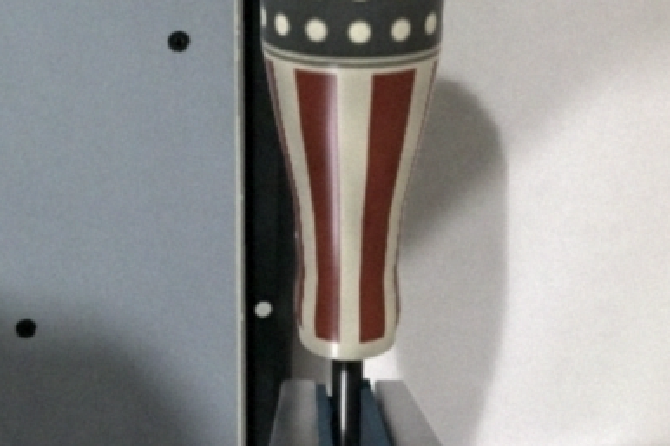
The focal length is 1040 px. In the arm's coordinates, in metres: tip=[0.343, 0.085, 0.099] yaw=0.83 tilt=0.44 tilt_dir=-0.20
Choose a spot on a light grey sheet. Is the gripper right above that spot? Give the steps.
Light grey sheet: pixel (240, 45)
Going straight down, the gripper lands at: (269, 270)
Gap right in the picture: about -0.008 m
Gap up in the picture: about 0.059 m
Picture right, in the arm's axes = (cos(yaw), sin(yaw)) = (cos(0.83), sin(0.83)) = (0.675, 0.738)
Picture up, in the arm's axes = (-sin(yaw), cos(yaw)) = (-0.738, 0.675)
Move = gap right * picture right + gap up * picture up = -0.008 * (0.675, 0.738) + 0.059 * (-0.738, 0.675) = (-0.049, 0.034) m
Target = tip + move = (0.343, 0.085) + (-0.049, 0.034) = (0.294, 0.119) m
Distance to move = sqrt((-0.049)^2 + 0.034^2) = 0.060 m
Lined up (within 0.02 m)? 0.060 >= 0.02, so no
